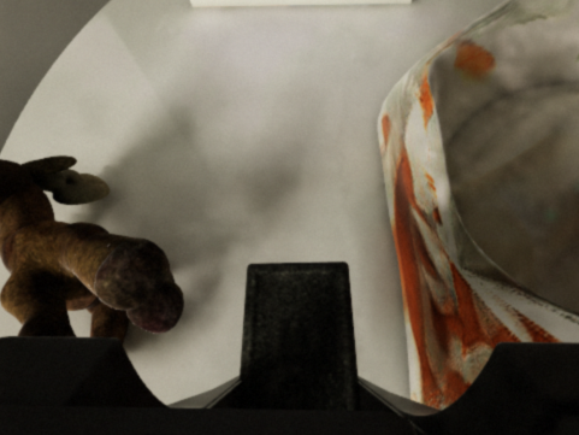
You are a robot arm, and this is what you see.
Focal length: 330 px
Q: what is distance of the point at (x=567, y=98) to the camera
A: About 0.243 metres.
Q: Where along the depth axis is the point at (x=24, y=368), counting from the camera?
A: That's 0.043 metres.
Q: Along the viewing direction, how far away is the brown moose toy seen at (x=123, y=266)?
A: Roughly 0.150 metres.
Q: Which object has the greater depth, the point at (x=199, y=12) or the point at (x=536, y=33)?
A: That's the point at (x=199, y=12).
Q: Assess if the point at (x=13, y=359) is at a larger distance from the camera than the point at (x=355, y=265).
A: No.
Q: how far the brown moose toy seen at (x=123, y=266) from the point at (x=199, y=12)
A: roughly 0.333 metres
